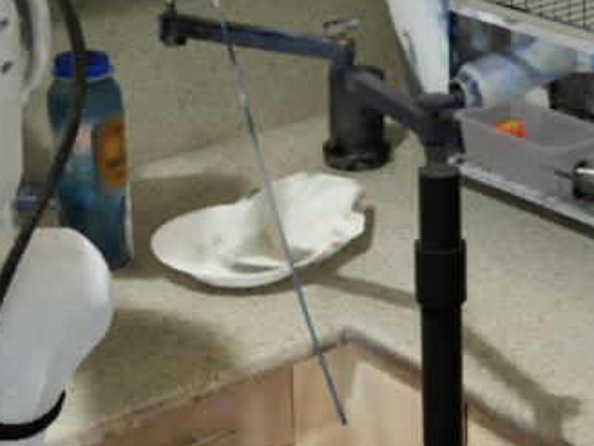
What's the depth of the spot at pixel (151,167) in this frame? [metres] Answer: Looks like 2.43m.
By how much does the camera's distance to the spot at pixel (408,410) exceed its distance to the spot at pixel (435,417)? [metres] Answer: About 0.69m.
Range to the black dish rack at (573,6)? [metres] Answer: That's 2.15m.
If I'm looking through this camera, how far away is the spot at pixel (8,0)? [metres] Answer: Around 1.09m.
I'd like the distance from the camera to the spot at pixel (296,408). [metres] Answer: Roughly 1.98m.
